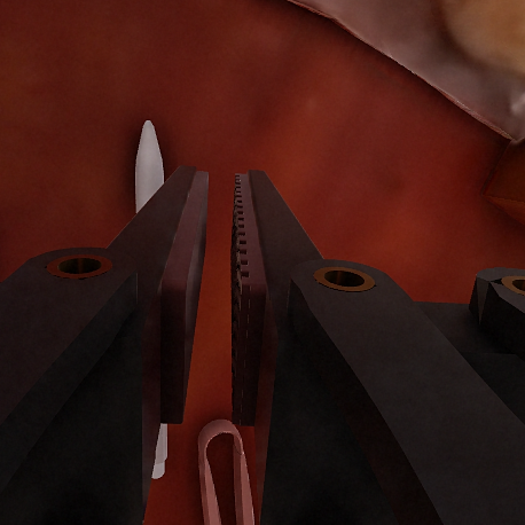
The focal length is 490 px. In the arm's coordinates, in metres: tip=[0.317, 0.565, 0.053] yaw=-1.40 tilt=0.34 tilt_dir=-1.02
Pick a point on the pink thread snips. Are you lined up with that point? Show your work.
Pink thread snips: pixel (212, 519)
Where the gripper would land: (168, 186)
Gap right in the image: about 0.020 m
Gap up in the image: about -0.142 m
Image right, in the arm's axes = (cos(yaw), sin(yaw)) = (cos(-1.40), sin(-1.40)) = (0.170, -0.985)
Image up, in the arm's axes = (-sin(yaw), cos(yaw)) = (0.985, 0.170)
Move = gap right * image right + gap up * image up = 0.020 * (0.170, -0.985) + (-0.142) * (0.985, 0.170) = (-0.136, -0.044) m
Target = tip + move = (0.317, 0.565) + (-0.136, -0.044) = (0.181, 0.521) m
Distance to move = sqrt((-0.136)^2 + (-0.044)^2) = 0.143 m
Lined up (within 0.02 m)? 0.143 >= 0.02, so no
